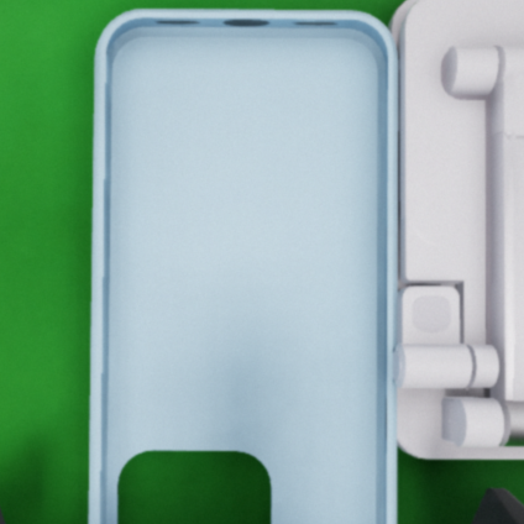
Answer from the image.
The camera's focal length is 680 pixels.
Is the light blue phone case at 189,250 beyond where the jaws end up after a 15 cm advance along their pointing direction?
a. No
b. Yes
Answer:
a. No
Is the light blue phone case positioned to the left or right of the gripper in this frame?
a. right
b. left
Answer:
b. left
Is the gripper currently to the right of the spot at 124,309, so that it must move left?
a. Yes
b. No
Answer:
a. Yes
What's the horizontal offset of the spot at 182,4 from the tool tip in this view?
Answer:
Left 1.2 cm.
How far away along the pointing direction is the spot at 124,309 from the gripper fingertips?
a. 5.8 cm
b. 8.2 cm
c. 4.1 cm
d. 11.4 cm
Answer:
a. 5.8 cm
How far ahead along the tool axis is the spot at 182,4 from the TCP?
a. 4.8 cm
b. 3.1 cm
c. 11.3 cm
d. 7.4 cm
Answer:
c. 11.3 cm
